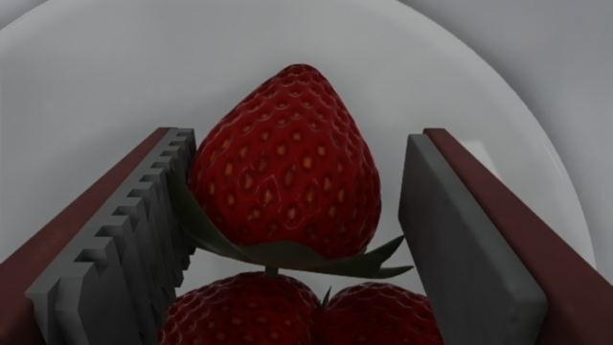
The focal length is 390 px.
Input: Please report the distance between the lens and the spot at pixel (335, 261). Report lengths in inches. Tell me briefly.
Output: 2.2in from the camera.
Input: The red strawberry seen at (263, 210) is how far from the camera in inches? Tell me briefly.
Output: Close to 2.2in.
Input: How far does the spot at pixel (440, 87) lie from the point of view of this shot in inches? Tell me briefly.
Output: The spot at pixel (440, 87) sits about 3.0in away.
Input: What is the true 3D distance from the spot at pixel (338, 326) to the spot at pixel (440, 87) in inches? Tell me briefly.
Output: Best guess: 2.0in.
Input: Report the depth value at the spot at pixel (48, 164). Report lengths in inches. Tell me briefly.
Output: I'd say 3.3in.
